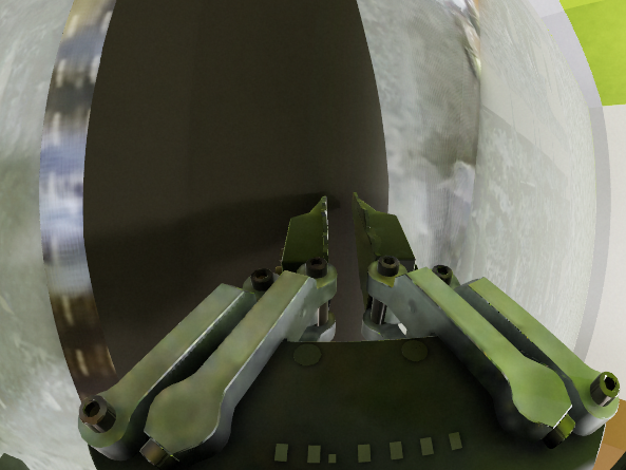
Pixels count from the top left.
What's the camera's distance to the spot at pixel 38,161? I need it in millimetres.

~88 mm.

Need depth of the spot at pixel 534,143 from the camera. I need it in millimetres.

~336 mm.

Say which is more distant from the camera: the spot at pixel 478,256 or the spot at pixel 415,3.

The spot at pixel 478,256.

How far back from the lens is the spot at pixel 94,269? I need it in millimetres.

~106 mm.

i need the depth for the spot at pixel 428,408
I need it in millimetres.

~37 mm.

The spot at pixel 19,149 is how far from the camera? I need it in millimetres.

~82 mm.

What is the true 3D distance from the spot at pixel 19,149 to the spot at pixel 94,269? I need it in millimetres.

~74 mm.

